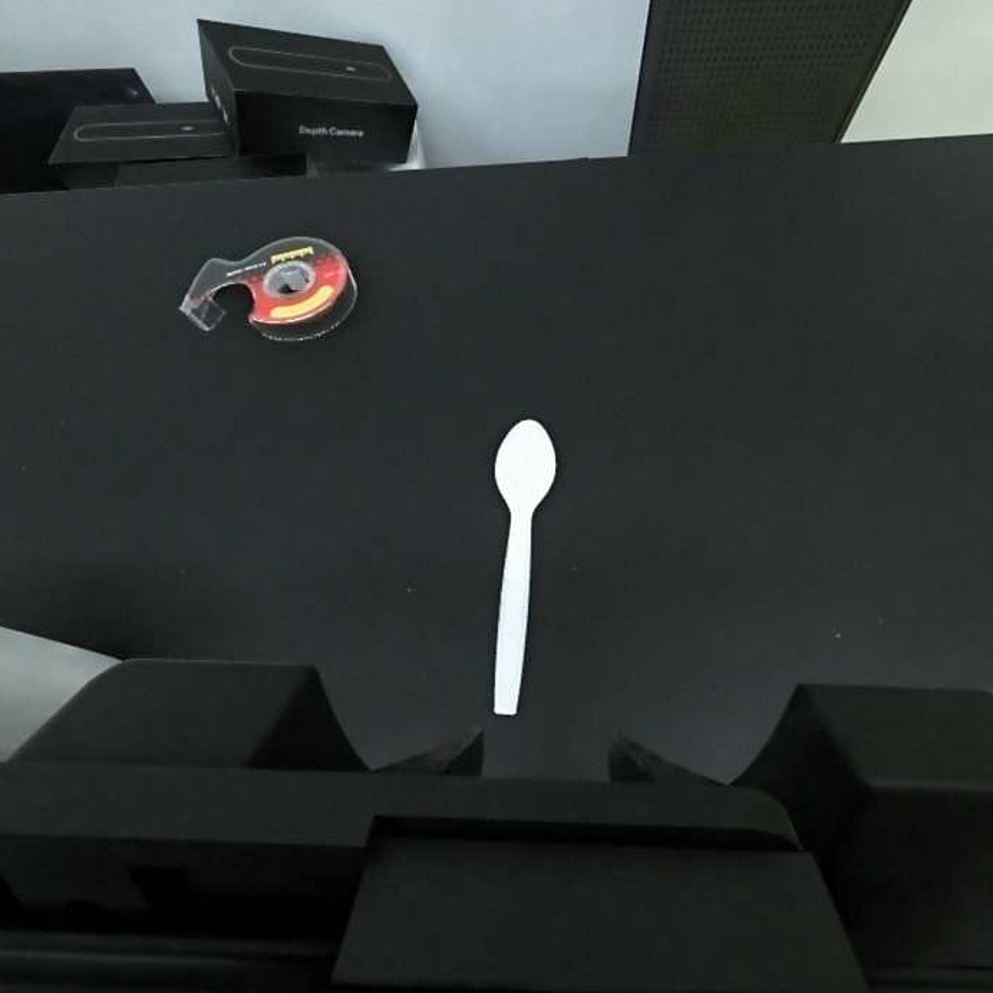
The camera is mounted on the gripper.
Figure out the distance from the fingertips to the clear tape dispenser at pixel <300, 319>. approx. 0.259 metres
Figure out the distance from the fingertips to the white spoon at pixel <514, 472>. approx. 0.136 metres
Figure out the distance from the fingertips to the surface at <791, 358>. approx. 0.254 metres
